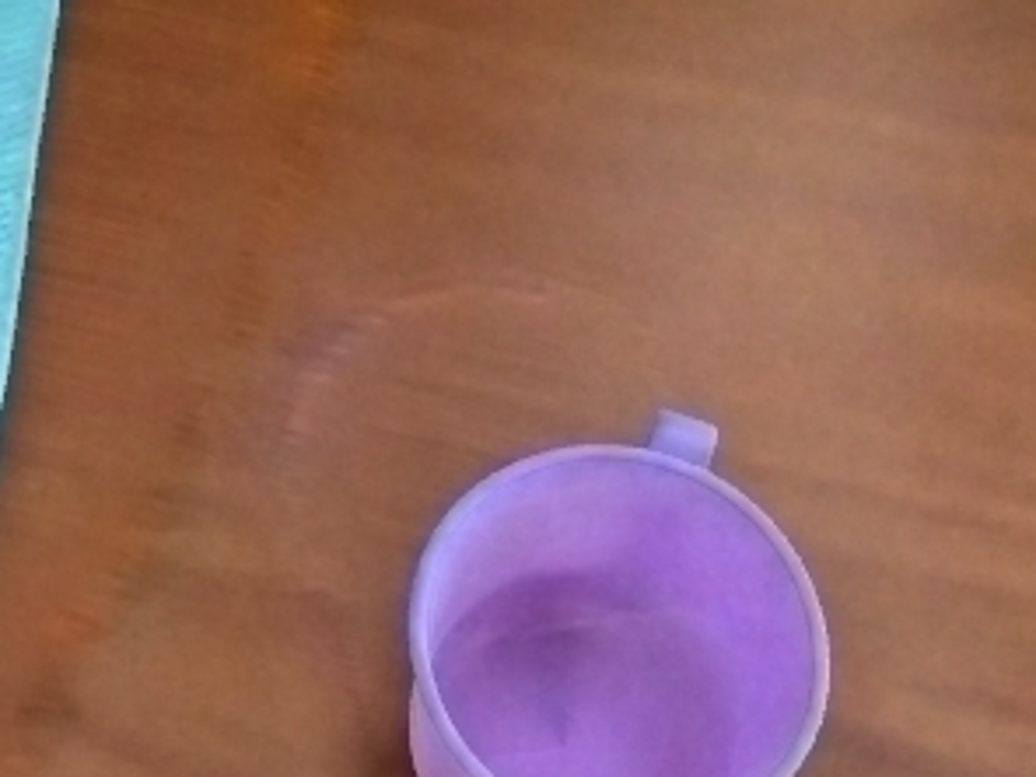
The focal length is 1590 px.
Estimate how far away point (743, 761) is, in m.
0.212
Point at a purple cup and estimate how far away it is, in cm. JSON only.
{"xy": [670, 712], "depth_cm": 23.8}
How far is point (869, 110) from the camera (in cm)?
29.4
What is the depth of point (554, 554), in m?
0.224
